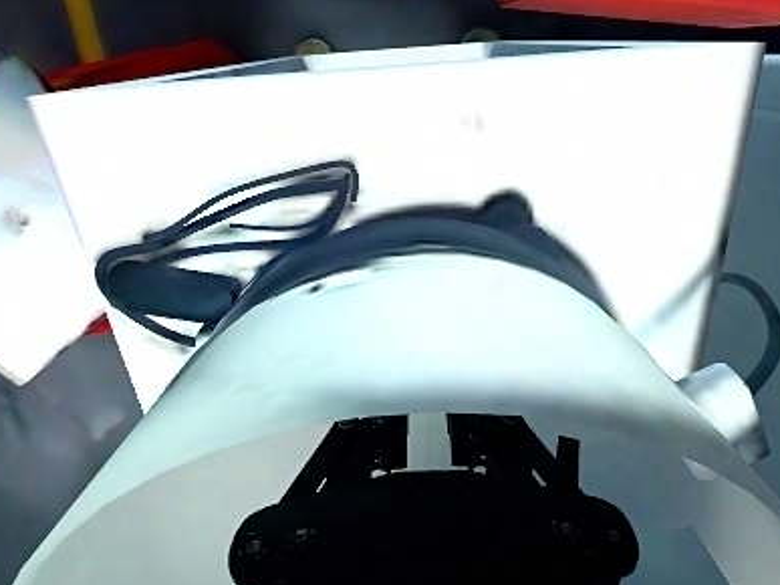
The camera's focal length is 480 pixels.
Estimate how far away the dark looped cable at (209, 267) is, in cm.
24.7
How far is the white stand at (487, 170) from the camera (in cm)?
24.0
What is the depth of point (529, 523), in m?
0.111
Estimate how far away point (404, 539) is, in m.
0.107
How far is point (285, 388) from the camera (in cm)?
12.1
